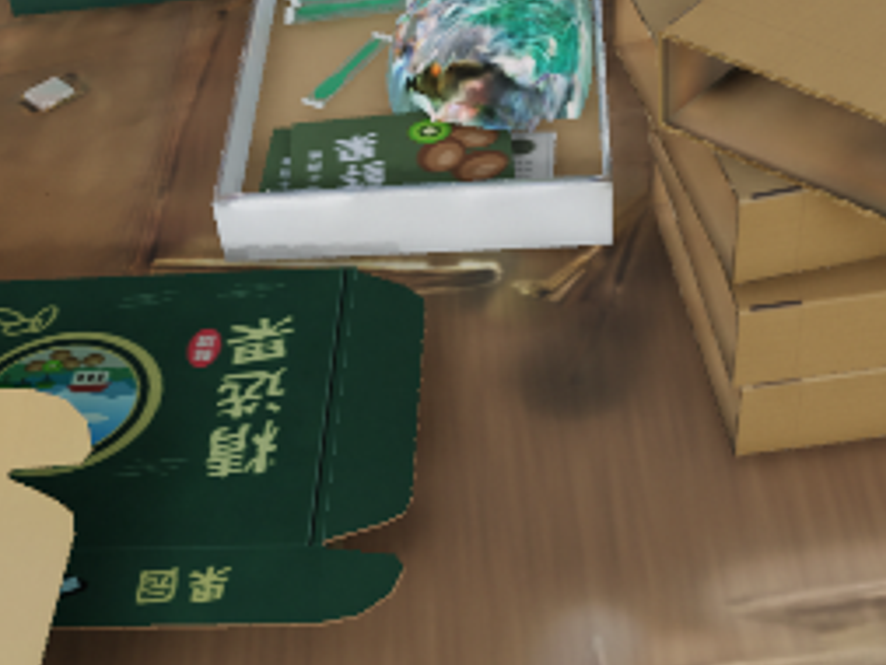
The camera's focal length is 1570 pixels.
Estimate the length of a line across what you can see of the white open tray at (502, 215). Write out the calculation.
True size ≈ 36.2 cm
Opposite edges: (235, 98), (605, 77)
Size in pixels = √((605 - 235)² + (98 - 77)²) = 371 px
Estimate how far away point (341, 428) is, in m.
1.158
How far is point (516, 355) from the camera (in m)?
1.297
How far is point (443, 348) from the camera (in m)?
1.311
